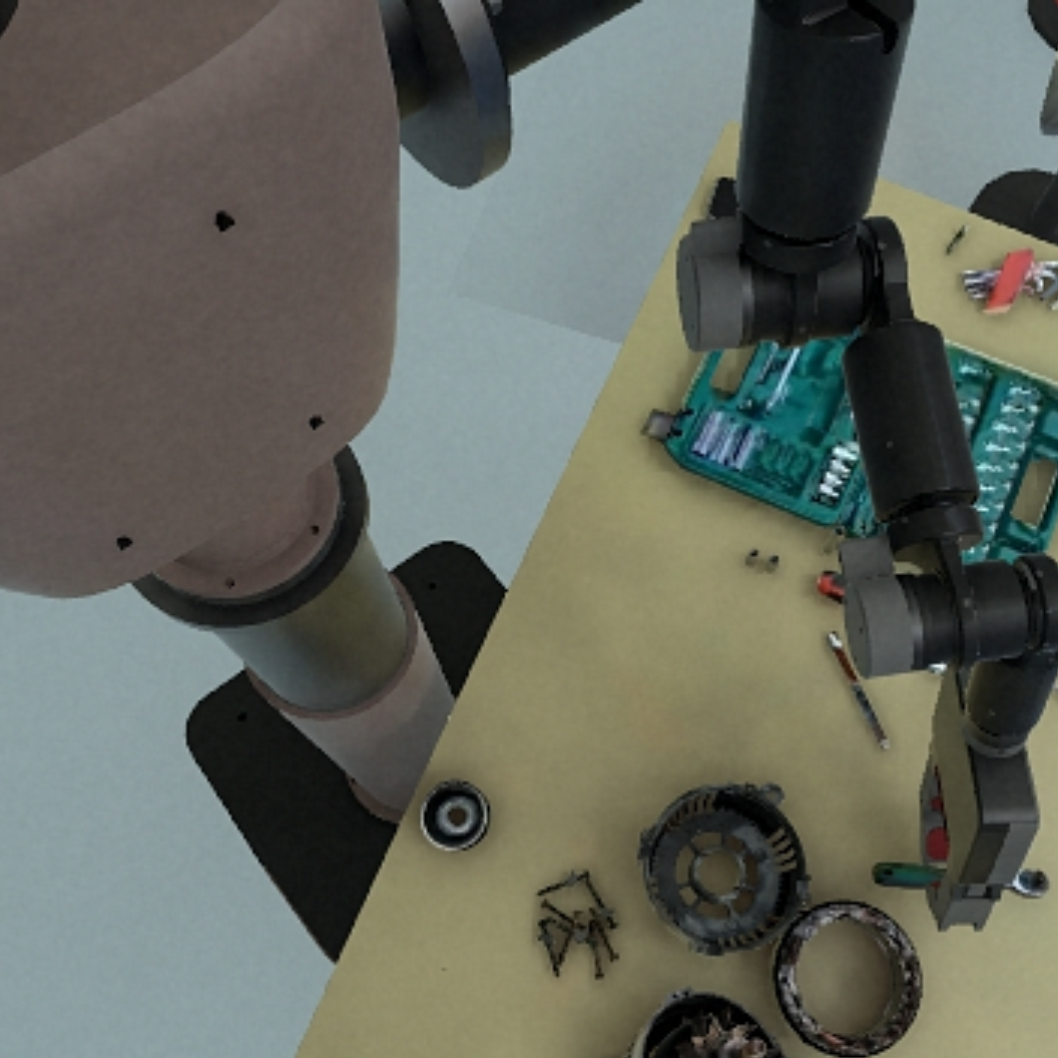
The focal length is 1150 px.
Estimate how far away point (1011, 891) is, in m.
1.014
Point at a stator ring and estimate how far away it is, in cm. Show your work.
Pixel: (819, 1038)
Opposite edges: (846, 899), (846, 1057)
Span in pixels = 1057 - 899 = 158 px
Real span ≈ 12.6 cm
Distance from the camera = focal length * real span / span in pixels = 1150 * 12.6 / 158 = 91.7 cm
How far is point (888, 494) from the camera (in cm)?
69.3
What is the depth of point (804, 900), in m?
0.998
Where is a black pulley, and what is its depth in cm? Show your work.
Pixel: (476, 828)
Opposite edges: (420, 816), (489, 816)
Span in pixels = 489 - 420 = 69 px
Real span ≈ 6.3 cm
Distance from the camera = focal length * real span / span in pixels = 1150 * 6.3 / 69 = 105.0 cm
